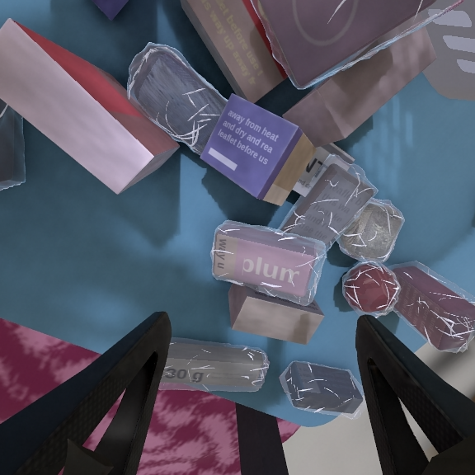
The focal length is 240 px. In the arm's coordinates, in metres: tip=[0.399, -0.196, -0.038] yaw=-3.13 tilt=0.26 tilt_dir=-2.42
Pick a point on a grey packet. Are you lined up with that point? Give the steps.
Grey packet: at (348, 195)
Where the gripper would land: (246, 262)
Error right in the image: about 0.060 m
Error up in the image: about 0.038 m
Image right, in the arm's axes = (cos(yaw), sin(yaw)) = (cos(-3.13), sin(-3.13)) = (-1.000, -0.012)
Image up, in the arm's axes = (-sin(yaw), cos(yaw)) = (0.012, -1.000)
Move = error right * image right + error up * image up = 0.060 * (-1.000, -0.012) + 0.038 * (0.012, -1.000) = (-0.060, -0.039) m
Goal = tip + move = (0.399, -0.196) + (-0.060, -0.039) = (0.339, -0.235) m
Distance to move = sqrt((-0.060)^2 + (-0.039)^2) = 0.072 m
Lined up (within 0.02 m)? 0.072 >= 0.02, so no
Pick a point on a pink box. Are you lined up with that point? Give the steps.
Pink box: at (254, 252)
Where the gripper would land: (246, 262)
Error right in the image: about 0.004 m
Error up in the image: about 0.007 m
Image right, in the arm's axes = (cos(yaw), sin(yaw)) = (cos(-3.13), sin(-3.13)) = (-1.000, -0.012)
Image up, in the arm's axes = (-sin(yaw), cos(yaw)) = (0.012, -1.000)
Move = error right * image right + error up * image up = 0.004 * (-1.000, -0.012) + 0.007 * (0.012, -1.000) = (-0.004, -0.007) m
Goal = tip + move = (0.399, -0.196) + (-0.004, -0.007) = (0.395, -0.203) m
Distance to move = sqrt((-0.004)^2 + (-0.007)^2) = 0.008 m
Lined up (within 0.02 m)? 0.008 < 0.02, so yes
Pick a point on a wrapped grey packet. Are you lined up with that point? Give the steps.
Wrapped grey packet: at (209, 364)
Where the gripper would land: (246, 262)
Error right in the image: about -0.030 m
Error up in the image: about -0.099 m
Image right, in the arm's axes = (cos(yaw), sin(yaw)) = (cos(-3.13), sin(-3.13)) = (-1.000, -0.012)
Image up, in the arm's axes = (-sin(yaw), cos(yaw)) = (0.012, -1.000)
Move = error right * image right + error up * image up = -0.030 * (-1.000, -0.012) + (-0.099) * (0.012, -1.000) = (0.029, 0.099) m
Goal = tip + move = (0.399, -0.196) + (0.029, 0.099) = (0.428, -0.097) m
Distance to move = sqrt(0.029^2 + 0.099^2) = 0.103 m
Lined up (within 0.02 m)? 0.103 >= 0.02, so no
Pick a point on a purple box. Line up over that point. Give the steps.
Purple box: at (249, 141)
Where the gripper would land: (246, 262)
Error right in the image: about 0.001 m
Error up in the image: about 0.069 m
Image right, in the arm's axes = (cos(yaw), sin(yaw)) = (cos(-3.13), sin(-3.13)) = (-1.000, -0.012)
Image up, in the arm's axes = (-sin(yaw), cos(yaw)) = (0.012, -1.000)
Move = error right * image right + error up * image up = 0.001 * (-1.000, -0.012) + 0.069 * (0.012, -1.000) = (0.000, -0.069) m
Goal = tip + move = (0.399, -0.196) + (0.000, -0.069) = (0.399, -0.265) m
Distance to move = sqrt(0.000^2 + (-0.069)^2) = 0.069 m
Lined up to begin with (within 0.02 m)? 0.069 >= 0.02, so no
